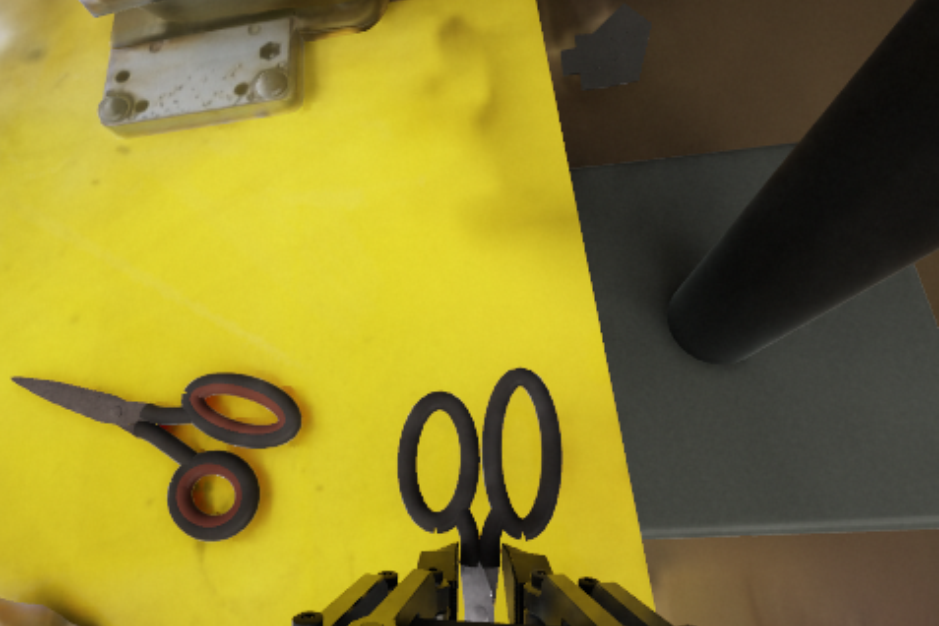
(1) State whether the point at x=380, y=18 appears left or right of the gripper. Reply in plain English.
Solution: The lateral correction needed for the point at x=380, y=18 is to the left.
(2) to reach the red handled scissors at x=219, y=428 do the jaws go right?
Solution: no
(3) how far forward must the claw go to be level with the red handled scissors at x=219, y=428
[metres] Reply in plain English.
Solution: For the fingertips to be even with the red handled scissors at x=219, y=428, the arm must advance 0.064 m.
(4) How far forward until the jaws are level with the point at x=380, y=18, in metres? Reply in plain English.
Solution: Along where the gripper points, the separation between its tips and the point at x=380, y=18 is 0.127 m.
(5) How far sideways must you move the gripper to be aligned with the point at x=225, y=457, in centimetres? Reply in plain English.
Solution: The off-center distance of the point at x=225, y=457 from the gripper centerline is 13.5 cm to the left.
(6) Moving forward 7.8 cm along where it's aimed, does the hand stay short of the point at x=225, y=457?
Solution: no
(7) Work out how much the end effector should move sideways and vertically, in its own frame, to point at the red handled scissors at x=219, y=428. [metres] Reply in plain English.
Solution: The sideways and vertical offset from the gripper's axis to the red handled scissors at x=219, y=428 is 0.140 m to the left and 0.041 m up.
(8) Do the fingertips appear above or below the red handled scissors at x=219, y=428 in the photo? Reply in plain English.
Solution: The fingertips appear below the red handled scissors at x=219, y=428 in the photo.
